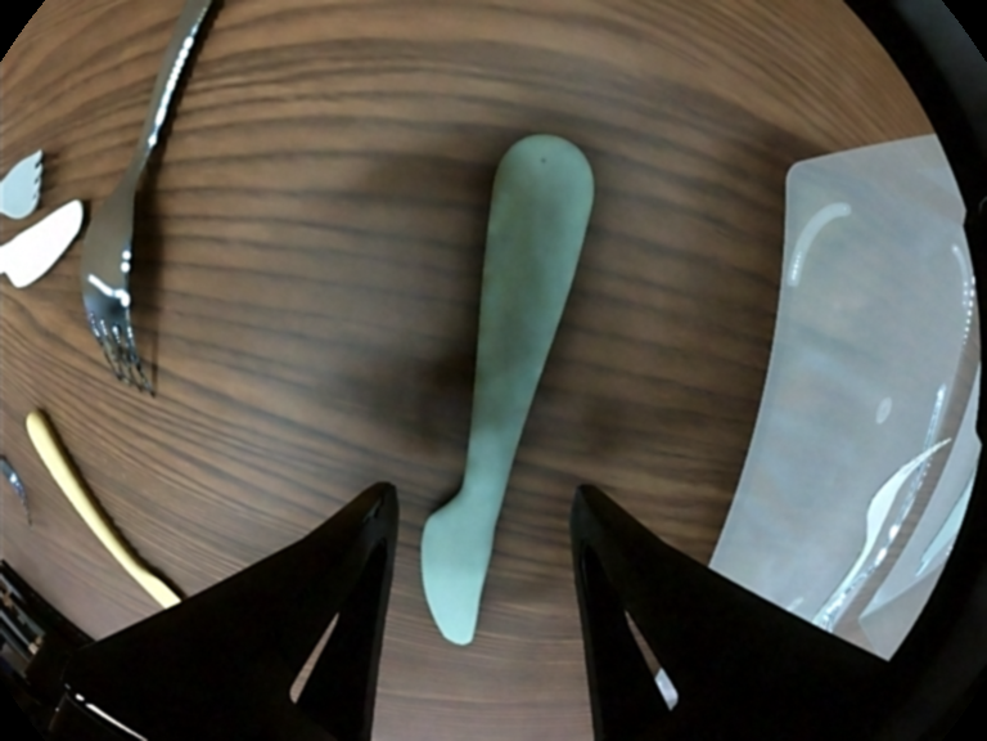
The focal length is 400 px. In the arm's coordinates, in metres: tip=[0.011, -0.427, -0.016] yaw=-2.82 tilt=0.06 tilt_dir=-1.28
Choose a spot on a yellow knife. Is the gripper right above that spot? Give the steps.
Yellow knife: pixel (54, 458)
Going straight down, the gripper lands at: (484, 486)
Offset right in the picture ≈ -0.202 m
Offset up in the picture ≈ -0.014 m (measured parallel to the ground, though from here the point appears above the landing spot)
Picture right, in the arm's axes = (cos(yaw), sin(yaw)) = (cos(-2.82), sin(-2.82)) = (-0.949, -0.316)
Picture up, in the arm's axes = (-sin(yaw), cos(yaw)) = (0.316, -0.949)
Move = offset right · picture right + offset up · picture up = -0.202 · (-0.949, -0.316) + (-0.014) · (0.316, -0.949) = (0.187, 0.077) m
New position = tip + move = (0.011, -0.427) + (0.187, 0.077) = (0.198, -0.350) m
Distance to move = √(0.187² + 0.077²) = 0.202 m
Lined up (within 0.02 m)? 0.202 ≥ 0.02, so no
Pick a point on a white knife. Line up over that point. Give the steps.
White knife: pixel (70, 218)
Going straight down, the gripper lands at: (484, 486)
Offset right in the picture ≈ -0.143 m
Offset up in the picture ≈ 0.084 m
Picture right, in the arm's axes = (cos(yaw), sin(yaw)) = (cos(-2.82), sin(-2.82)) = (-0.949, -0.316)
Picture up, in the arm's axes = (-sin(yaw), cos(yaw)) = (0.316, -0.949)
Move = offset right · picture right + offset up · picture up = -0.143 · (-0.949, -0.316) + 0.084 · (0.316, -0.949) = (0.162, -0.035) m
New position = tip + move = (0.011, -0.427) + (0.162, -0.035) = (0.173, -0.462) m
Distance to move = √(0.162² + (-0.035)²) = 0.166 m
Already lined up (within 0.02 m)? 0.166 ≥ 0.02, so no
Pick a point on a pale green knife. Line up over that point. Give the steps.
Pale green knife: pixel (545, 233)
Going straight down, the gripper lands at: (484, 486)
Offset right in the picture ≈ 0.012 m
Offset up in the picture ≈ 0.065 m
Picture right, in the arm's axes = (cos(yaw), sin(yaw)) = (cos(-2.82), sin(-2.82)) = (-0.949, -0.316)
Picture up, in the arm's axes = (-sin(yaw), cos(yaw)) = (0.316, -0.949)
Move = offset right · picture right + offset up · picture up = 0.012 · (-0.949, -0.316) + 0.065 · (0.316, -0.949) = (0.009, -0.065) m
New position = tip + move = (0.011, -0.427) + (0.009, -0.065) = (0.020, -0.492) m
Distance to move = √(0.009² + (-0.065)²) = 0.066 m
Already lined up (within 0.02 m)? 0.066 ≥ 0.02, so no
